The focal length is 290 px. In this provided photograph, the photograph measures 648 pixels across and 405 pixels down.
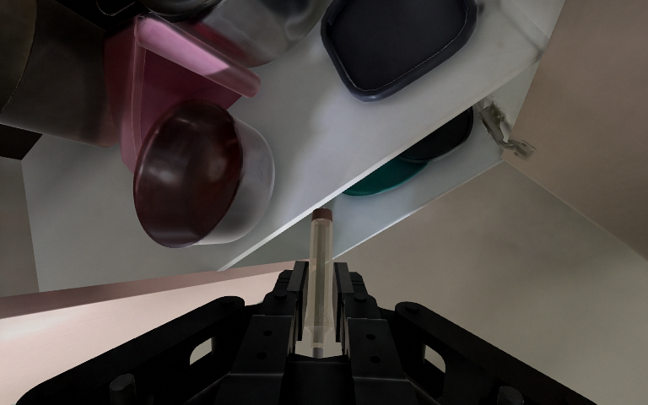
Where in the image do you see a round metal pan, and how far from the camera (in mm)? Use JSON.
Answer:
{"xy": [187, 190], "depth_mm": 394}

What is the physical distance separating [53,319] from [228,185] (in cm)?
19.9

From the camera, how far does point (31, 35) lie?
44.3cm

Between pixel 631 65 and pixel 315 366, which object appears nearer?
pixel 315 366

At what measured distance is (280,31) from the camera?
317mm

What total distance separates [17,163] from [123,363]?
0.817 metres

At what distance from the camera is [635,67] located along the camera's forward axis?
18.0 centimetres

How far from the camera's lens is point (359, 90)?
0.291 m

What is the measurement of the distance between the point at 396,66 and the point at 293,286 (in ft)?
0.823

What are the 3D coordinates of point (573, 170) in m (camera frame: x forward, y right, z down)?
(0.353, 0.299, -0.038)

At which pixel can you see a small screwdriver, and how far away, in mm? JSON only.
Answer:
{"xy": [321, 252], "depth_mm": 158}

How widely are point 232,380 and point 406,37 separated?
0.317 meters

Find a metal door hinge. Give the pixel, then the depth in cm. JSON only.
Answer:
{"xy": [493, 112], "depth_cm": 41.9}

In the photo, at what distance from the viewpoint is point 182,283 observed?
31.4 centimetres

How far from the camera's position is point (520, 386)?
7.1cm

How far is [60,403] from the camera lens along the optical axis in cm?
6.2

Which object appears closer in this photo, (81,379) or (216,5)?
(81,379)

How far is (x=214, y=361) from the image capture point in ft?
0.339

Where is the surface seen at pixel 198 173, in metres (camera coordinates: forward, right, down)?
(0.391, -0.166, -0.039)

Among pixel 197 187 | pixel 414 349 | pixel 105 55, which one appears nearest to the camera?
pixel 414 349
